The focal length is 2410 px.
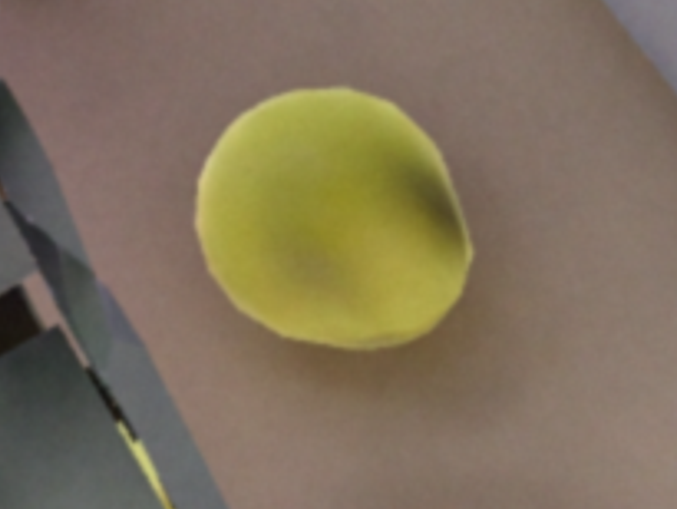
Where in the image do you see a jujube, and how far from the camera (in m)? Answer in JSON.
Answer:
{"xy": [325, 246], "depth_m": 0.324}

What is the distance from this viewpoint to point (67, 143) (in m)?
0.387

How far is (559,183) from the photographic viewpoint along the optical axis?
36.1 cm

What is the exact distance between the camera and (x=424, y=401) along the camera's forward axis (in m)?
0.345

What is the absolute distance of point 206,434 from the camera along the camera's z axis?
0.350 metres

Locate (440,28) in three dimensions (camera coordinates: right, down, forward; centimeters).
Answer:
(1.6, -3.6, 38.3)

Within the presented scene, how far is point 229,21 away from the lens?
394mm

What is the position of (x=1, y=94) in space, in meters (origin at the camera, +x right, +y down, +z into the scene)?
(-0.025, -0.012, 0.178)

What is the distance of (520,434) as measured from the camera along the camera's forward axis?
33.8 centimetres

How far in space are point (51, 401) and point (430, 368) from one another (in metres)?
0.137

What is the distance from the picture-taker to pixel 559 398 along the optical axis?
1.116 ft

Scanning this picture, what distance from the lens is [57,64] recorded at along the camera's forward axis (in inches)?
15.64
